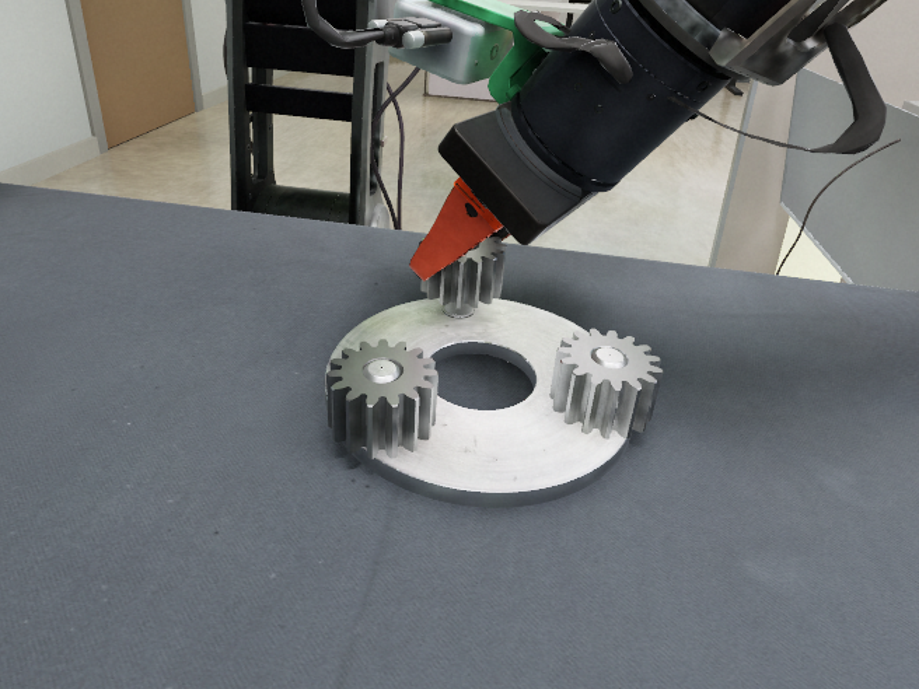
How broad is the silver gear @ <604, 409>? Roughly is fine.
4 cm
